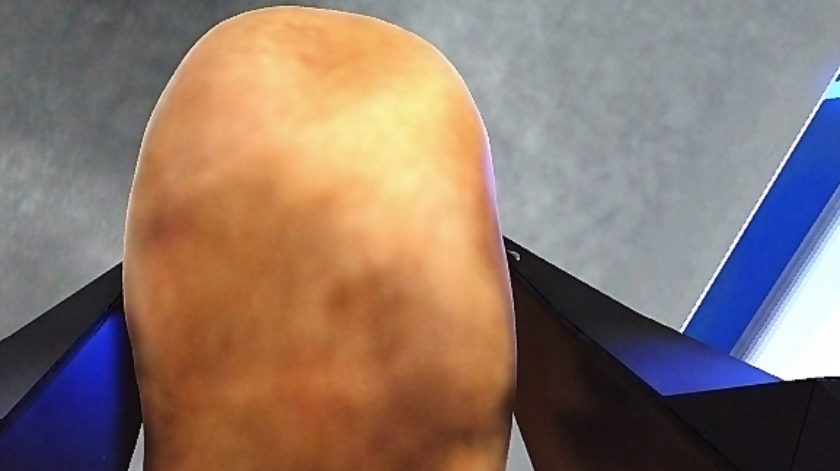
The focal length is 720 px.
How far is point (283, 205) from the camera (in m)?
0.088
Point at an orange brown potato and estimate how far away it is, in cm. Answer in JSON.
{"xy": [377, 314], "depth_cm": 8.5}
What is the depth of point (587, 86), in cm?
22.9
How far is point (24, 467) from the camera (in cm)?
7.6
